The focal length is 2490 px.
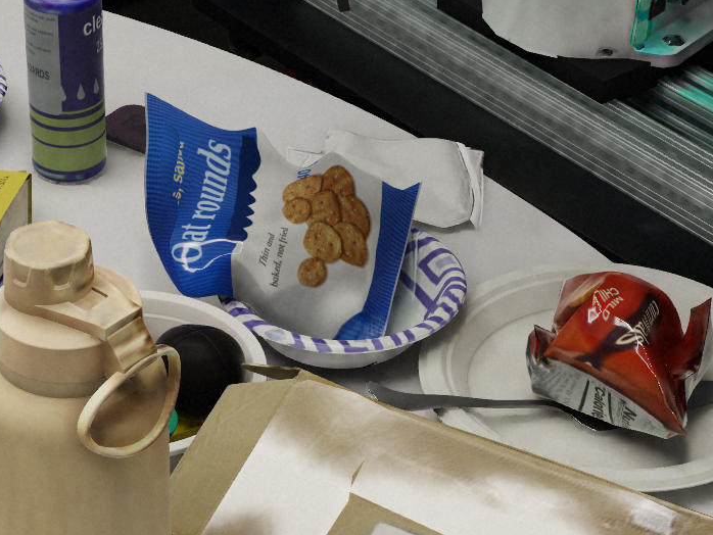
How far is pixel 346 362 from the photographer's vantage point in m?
1.482

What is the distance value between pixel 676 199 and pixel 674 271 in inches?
2.62

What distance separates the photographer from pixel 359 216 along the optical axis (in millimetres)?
1524

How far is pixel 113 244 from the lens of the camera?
5.254ft

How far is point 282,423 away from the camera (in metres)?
1.319

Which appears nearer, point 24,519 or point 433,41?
point 24,519

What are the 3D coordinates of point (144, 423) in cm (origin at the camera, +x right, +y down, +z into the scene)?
(-9.7, 7.2, 114.3)

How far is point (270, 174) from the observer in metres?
1.524

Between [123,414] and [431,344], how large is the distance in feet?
1.266

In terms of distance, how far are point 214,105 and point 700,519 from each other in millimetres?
616

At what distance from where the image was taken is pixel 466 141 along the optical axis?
1.715 metres

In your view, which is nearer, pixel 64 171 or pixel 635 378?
pixel 635 378

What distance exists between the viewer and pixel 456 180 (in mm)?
1660

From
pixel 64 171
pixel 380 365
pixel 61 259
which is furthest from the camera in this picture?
pixel 64 171

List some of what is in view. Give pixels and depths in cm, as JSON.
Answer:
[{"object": "purple spray bottle", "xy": [65, 48], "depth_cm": 160.0}, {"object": "blue snack bag", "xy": [306, 222], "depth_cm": 149.7}, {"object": "red snack bag", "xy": [606, 371], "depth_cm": 139.8}]

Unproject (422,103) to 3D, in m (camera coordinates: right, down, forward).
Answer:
(0.046, -0.115, 1.755)

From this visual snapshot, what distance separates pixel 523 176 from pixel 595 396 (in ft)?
0.967

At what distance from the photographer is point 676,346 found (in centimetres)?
144.1
